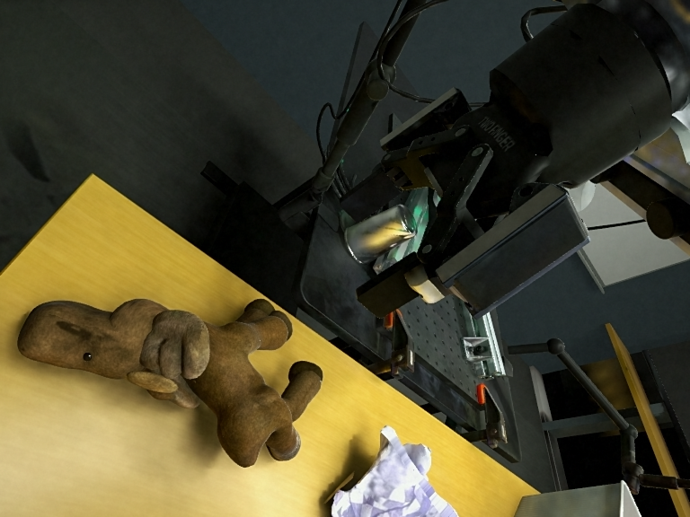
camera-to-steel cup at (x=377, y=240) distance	57.4 cm
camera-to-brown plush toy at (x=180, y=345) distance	25.1 cm
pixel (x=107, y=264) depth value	32.0 cm
